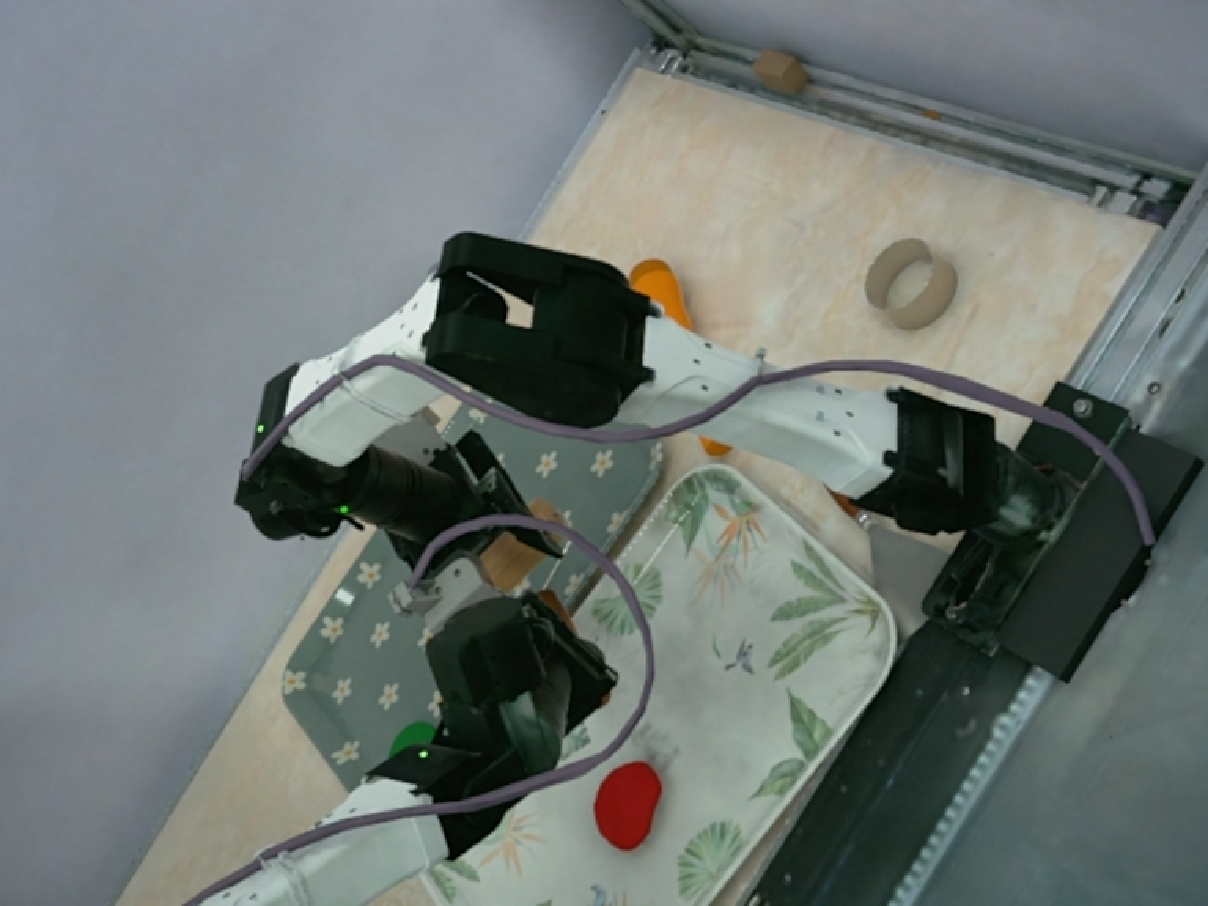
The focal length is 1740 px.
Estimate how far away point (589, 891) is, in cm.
141.9
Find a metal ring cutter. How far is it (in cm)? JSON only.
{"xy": [927, 299], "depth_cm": 141.1}
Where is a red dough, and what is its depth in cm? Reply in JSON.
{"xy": [633, 821], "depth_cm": 139.2}
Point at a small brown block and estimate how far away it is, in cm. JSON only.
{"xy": [774, 71], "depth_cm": 172.6}
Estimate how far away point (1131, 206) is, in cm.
136.9
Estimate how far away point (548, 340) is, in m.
1.07
